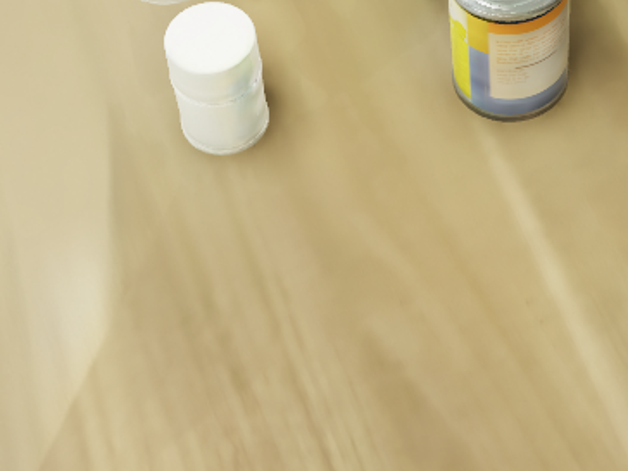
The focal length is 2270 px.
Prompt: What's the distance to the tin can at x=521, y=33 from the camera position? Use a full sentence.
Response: Relative to the camera, the tin can at x=521, y=33 sits at a depth of 840 millimeters.

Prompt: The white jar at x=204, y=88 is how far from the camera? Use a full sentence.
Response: The distance between the lens and the white jar at x=204, y=88 is 851 millimeters.

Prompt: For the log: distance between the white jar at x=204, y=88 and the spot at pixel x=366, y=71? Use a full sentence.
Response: In the real scene, the white jar at x=204, y=88 and the spot at pixel x=366, y=71 are separated by 82 millimeters, point to point.

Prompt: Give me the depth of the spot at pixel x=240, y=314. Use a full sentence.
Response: Looking through the camera, the spot at pixel x=240, y=314 is about 846 millimeters away.

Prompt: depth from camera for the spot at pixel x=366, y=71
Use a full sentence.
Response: Judging by eye, the spot at pixel x=366, y=71 is 904 millimeters from the camera.

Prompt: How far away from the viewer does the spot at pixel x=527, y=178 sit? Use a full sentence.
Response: The range from the camera to the spot at pixel x=527, y=178 is 870 millimeters.

